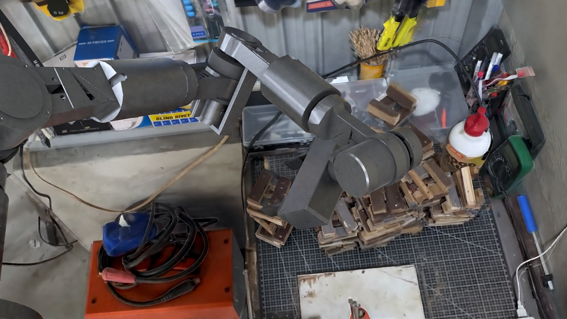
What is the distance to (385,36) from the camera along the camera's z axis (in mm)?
1089

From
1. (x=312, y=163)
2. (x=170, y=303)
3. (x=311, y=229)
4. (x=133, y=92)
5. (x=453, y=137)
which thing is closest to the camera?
(x=133, y=92)

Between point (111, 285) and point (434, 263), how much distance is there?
33.26 inches

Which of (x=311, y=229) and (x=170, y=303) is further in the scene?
(x=170, y=303)

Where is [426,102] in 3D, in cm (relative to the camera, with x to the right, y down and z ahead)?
(28.6, -11.4, 119.0)

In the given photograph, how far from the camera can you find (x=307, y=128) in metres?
0.809

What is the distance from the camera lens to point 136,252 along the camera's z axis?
1451 mm

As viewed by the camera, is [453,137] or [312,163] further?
[453,137]

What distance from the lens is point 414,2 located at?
100.0 cm

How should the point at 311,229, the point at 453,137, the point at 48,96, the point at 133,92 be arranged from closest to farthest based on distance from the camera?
the point at 48,96 < the point at 133,92 < the point at 453,137 < the point at 311,229

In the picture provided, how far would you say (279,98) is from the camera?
31.81 inches

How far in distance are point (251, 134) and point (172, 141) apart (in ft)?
0.873

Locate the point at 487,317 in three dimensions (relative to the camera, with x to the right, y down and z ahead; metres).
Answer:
(0.345, 0.266, 1.006)

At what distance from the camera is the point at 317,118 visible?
76.9 cm

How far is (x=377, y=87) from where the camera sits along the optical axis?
3.996ft

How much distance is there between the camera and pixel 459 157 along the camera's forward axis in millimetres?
1022

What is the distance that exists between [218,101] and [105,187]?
0.663m

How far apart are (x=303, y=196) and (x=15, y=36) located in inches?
22.58

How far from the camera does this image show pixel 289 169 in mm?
1176

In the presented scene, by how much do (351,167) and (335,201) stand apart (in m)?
0.171

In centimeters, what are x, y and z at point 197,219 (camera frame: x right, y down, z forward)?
(-23.2, 16.0, 159.9)

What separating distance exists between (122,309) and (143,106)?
2.921ft

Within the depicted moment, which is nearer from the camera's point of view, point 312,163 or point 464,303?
point 312,163
